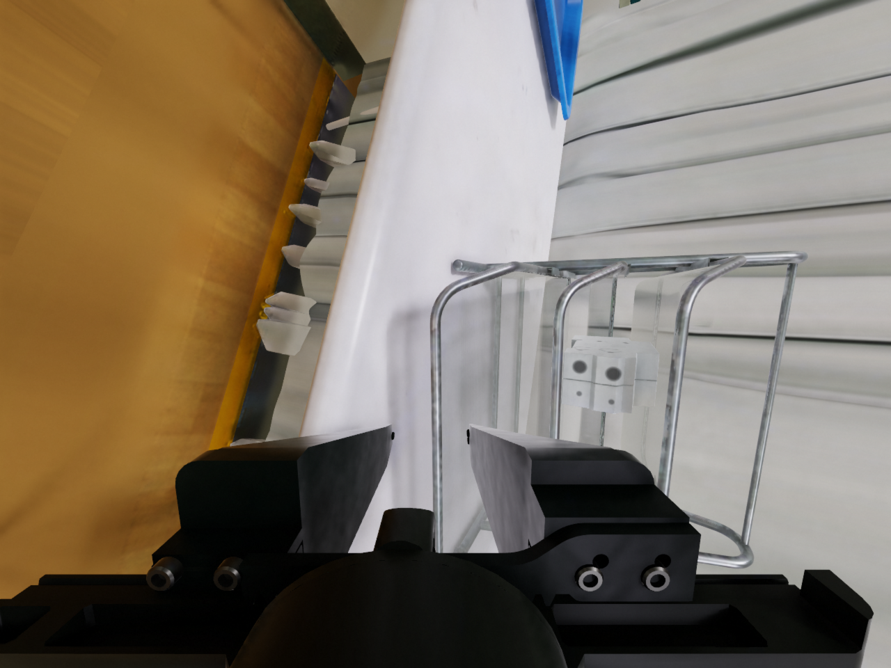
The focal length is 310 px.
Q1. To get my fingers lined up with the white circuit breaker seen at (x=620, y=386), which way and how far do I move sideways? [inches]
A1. Right 4.2 inches.

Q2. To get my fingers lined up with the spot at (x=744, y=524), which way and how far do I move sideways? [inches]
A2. Right 11.4 inches.

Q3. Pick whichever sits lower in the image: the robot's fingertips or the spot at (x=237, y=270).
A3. The robot's fingertips.

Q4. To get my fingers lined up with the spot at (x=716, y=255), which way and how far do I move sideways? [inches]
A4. Right 8.8 inches.

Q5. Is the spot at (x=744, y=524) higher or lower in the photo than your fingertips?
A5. Lower.

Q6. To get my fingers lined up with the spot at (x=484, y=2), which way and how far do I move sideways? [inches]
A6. Right 1.6 inches.

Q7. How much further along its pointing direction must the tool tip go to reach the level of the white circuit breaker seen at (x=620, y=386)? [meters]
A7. 0.028 meters.

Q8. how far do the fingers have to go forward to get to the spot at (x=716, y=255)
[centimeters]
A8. 11.2 centimeters.

